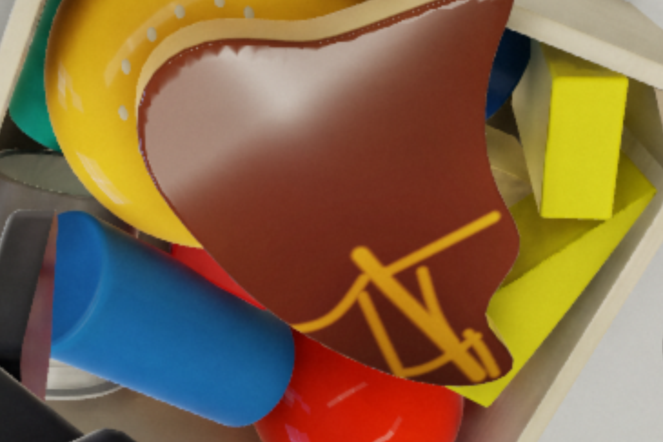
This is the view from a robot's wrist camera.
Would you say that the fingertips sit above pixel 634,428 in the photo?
yes

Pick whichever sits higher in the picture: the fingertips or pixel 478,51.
pixel 478,51

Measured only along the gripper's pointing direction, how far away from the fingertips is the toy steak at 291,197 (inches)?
1.2

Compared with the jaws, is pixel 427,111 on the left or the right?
right

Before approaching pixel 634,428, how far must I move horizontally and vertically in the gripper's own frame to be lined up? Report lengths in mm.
98 to the right and 115 down

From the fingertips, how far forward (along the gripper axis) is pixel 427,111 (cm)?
3.2

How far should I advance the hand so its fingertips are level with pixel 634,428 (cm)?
10.5

